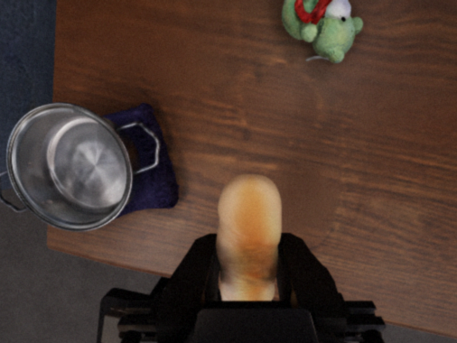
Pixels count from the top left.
In the camera picture, the vertical way to aim at the silver metal pot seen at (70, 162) is up.
The silver metal pot lies at roughly 20.3 centimetres from the camera.
The planar move that aligns the end effector with the green plush toy is 5.5 centimetres right and 12.7 centimetres up.
For the fingertips to be even with the green plush toy, the arm must advance 10.9 centimetres.
The left/right displacement of the silver metal pot relative to the tool tip is 15.8 centimetres left.
